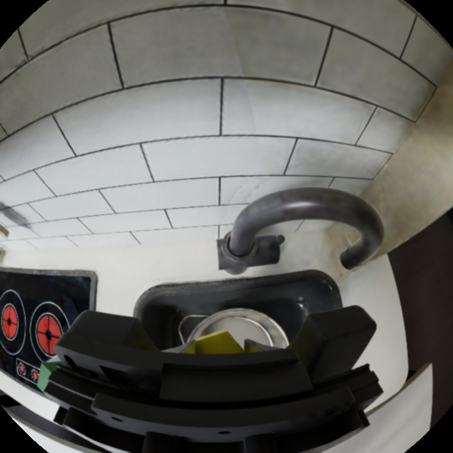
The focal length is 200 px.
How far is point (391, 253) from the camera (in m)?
0.839
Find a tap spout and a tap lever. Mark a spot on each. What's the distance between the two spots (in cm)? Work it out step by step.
Tap spout: at (357, 208), depth ~ 9.7 cm
Tap lever: at (274, 247), depth ~ 18.7 cm
Offset in the image plane ~ 4.2 cm
Depth offset = 18.7 - 9.7 = 9.0 cm
Straight-line distance = sqrt(offset in the image plane**2 + depth offset**2) = sqrt(4.2**2 + 9.0**2) = 9.9 cm
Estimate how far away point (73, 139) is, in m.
0.090
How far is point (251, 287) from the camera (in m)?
0.210
